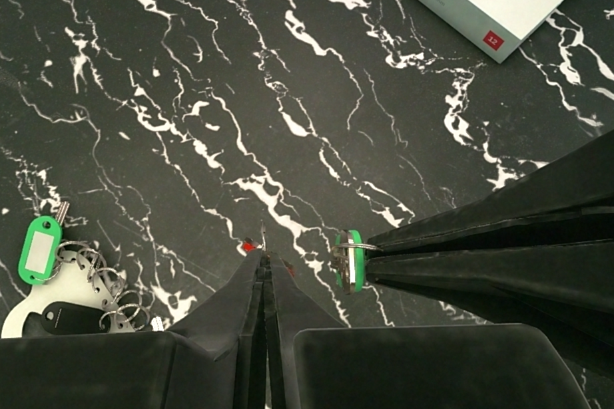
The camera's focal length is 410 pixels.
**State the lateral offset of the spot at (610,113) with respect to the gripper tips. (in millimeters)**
270 millimeters right

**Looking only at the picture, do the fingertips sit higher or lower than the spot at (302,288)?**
higher

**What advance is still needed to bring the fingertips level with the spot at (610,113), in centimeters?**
~17.5 centimeters

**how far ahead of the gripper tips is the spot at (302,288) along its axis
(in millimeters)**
~64 millimeters

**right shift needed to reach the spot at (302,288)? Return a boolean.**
true

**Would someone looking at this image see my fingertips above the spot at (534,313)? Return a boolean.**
true

